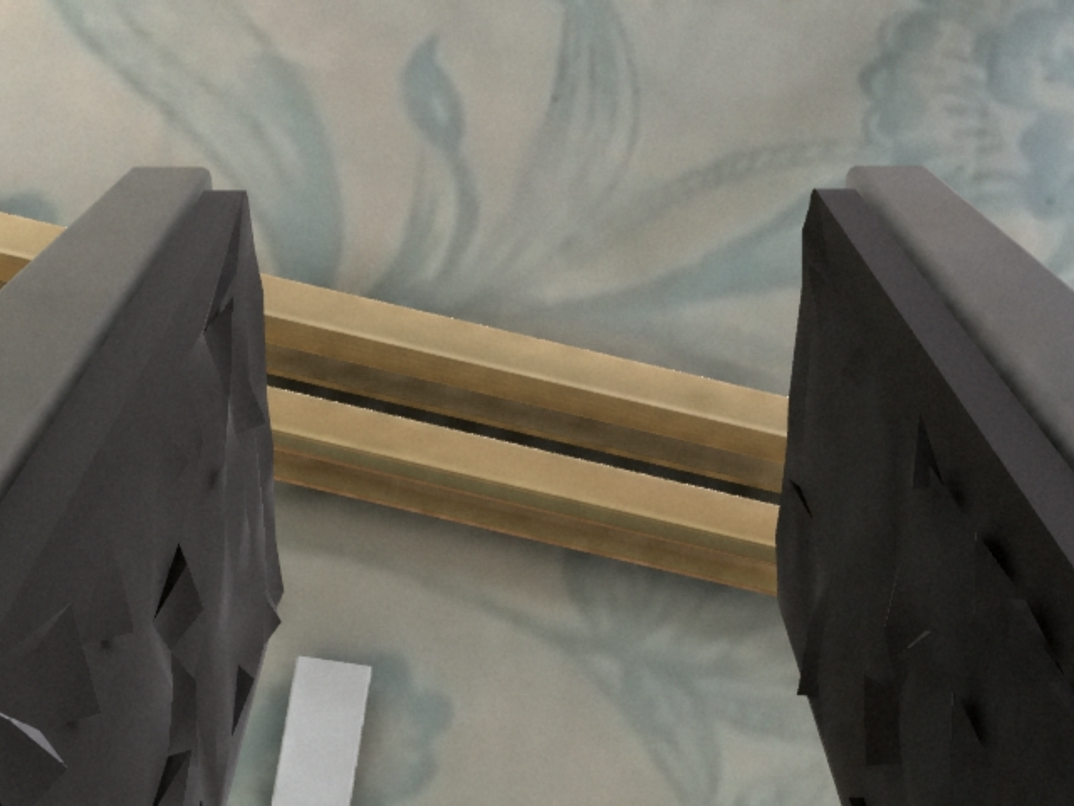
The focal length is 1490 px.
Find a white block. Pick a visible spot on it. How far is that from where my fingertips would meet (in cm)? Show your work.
Where the fingertips would meet: at (529, 404), depth ≈ 7.9 cm
White block: at (336, 716), depth ≈ 20.3 cm
Forward = object depth - fingertip depth = 20.3 - 7.9 = 12.4 cm
Right of the fingertips ≈ -2.5 cm
Down from the fingertips ≈ 4.3 cm
Total distance = √(forward² + right² + down²) = √(12.4² + (-2.5)² + 4.3²) = 13.4 cm
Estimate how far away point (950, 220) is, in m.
0.066
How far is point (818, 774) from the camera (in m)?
0.211
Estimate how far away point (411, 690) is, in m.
0.210
